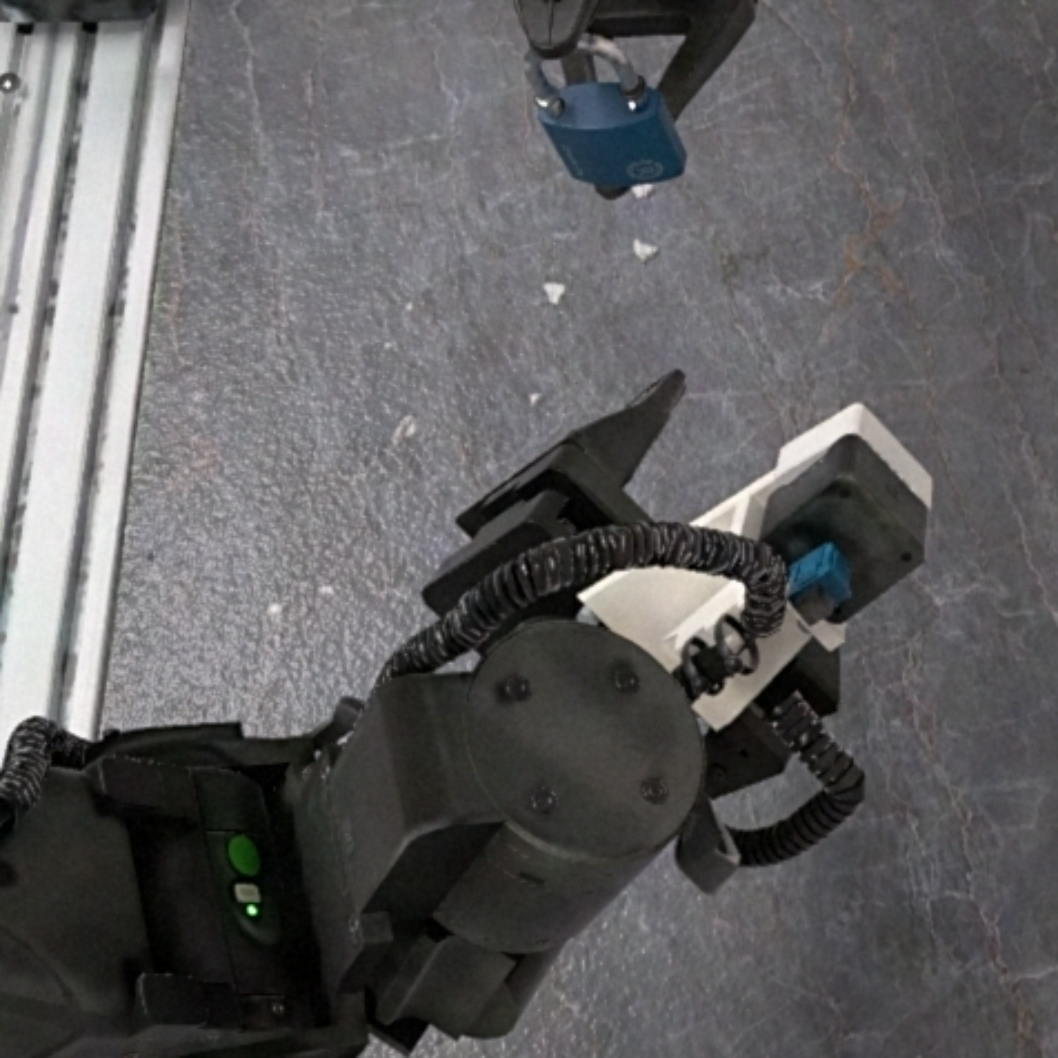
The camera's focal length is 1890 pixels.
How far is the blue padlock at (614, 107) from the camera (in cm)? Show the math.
Physical size ≈ 3.6 cm
Edge pixels: (549, 137), (657, 89)
Size in the image = √((657 - 549)² + (137 - 89)²) = 118 px
Distance = focal length × physical size / size in the image = 1890 × 3.6 / 118 = 57.7 cm
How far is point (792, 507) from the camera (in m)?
0.452
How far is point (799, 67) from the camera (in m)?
0.801
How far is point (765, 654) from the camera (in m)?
0.498
